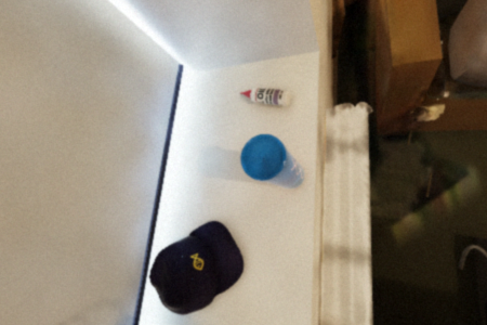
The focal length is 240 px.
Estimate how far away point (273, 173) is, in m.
0.392
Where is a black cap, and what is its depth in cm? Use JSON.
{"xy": [209, 269], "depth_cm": 57.9}
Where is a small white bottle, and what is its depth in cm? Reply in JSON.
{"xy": [255, 94], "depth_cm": 65.2}
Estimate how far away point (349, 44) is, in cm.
138.8
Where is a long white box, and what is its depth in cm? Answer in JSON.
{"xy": [345, 228], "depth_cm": 64.5}
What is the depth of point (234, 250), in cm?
58.9
